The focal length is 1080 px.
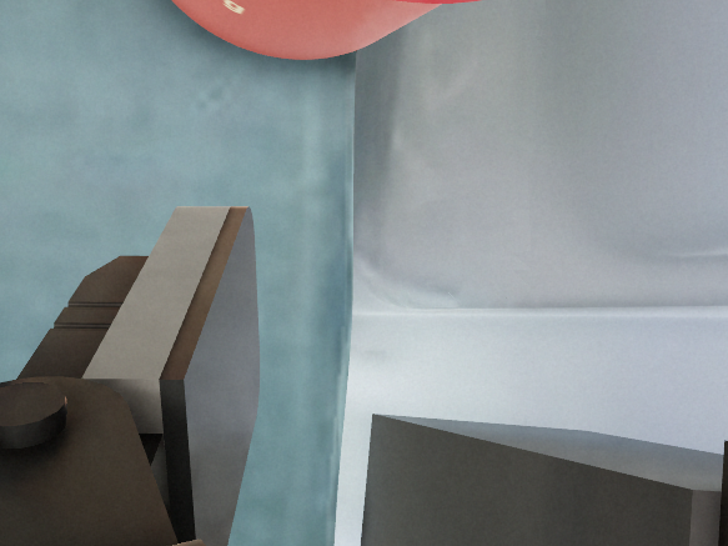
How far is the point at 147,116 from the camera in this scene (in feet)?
0.914

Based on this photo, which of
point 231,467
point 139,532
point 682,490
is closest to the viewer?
point 139,532

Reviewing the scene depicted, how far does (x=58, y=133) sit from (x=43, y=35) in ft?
0.082

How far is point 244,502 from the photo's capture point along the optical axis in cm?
28.0

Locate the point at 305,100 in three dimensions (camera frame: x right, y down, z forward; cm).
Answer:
(-1.6, -4.6, 29.0)

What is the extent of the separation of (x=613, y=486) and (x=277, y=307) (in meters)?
0.146

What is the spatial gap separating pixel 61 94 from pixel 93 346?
0.205 meters

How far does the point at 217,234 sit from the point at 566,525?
32.4 centimetres

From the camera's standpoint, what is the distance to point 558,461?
0.403 metres

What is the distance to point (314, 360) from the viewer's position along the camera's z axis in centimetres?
28.7

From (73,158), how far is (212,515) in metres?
0.207

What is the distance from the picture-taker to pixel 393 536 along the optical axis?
574mm

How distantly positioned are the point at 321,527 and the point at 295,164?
9.7cm

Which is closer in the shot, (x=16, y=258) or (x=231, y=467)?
(x=231, y=467)

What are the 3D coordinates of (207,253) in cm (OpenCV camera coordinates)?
(-1.3, -0.2, 8.9)

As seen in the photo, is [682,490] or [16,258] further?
[682,490]

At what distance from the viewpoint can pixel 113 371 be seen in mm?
70

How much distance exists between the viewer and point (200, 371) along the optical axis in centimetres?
7.6

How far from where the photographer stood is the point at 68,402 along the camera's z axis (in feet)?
0.212

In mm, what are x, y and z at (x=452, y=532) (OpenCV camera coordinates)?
(41, 119, 496)

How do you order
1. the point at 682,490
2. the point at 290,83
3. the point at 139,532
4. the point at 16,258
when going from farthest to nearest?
the point at 682,490
the point at 290,83
the point at 16,258
the point at 139,532

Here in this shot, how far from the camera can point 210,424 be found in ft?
0.262

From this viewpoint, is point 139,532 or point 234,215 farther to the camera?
point 234,215
